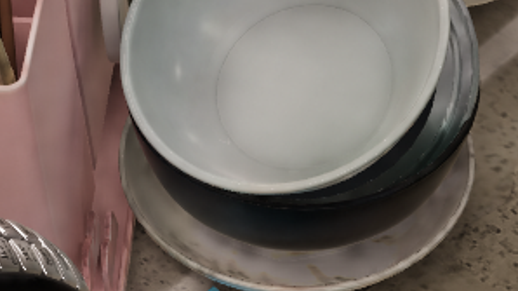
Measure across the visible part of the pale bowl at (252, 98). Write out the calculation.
Real size ≈ 15.2 cm
Opposite edges: (121, 40), (448, 40)
Size in the image = 448 - 121 = 327 px
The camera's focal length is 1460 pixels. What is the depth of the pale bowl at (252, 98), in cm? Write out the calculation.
Depth = focal length × real size / size in the image = 1460 × 15.2 / 327 = 67.9 cm
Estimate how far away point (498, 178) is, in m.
0.76
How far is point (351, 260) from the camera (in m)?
0.72
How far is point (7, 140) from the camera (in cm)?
59.5
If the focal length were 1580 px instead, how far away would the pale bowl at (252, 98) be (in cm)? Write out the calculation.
Depth = focal length × real size / size in the image = 1580 × 15.2 / 327 = 73.4 cm
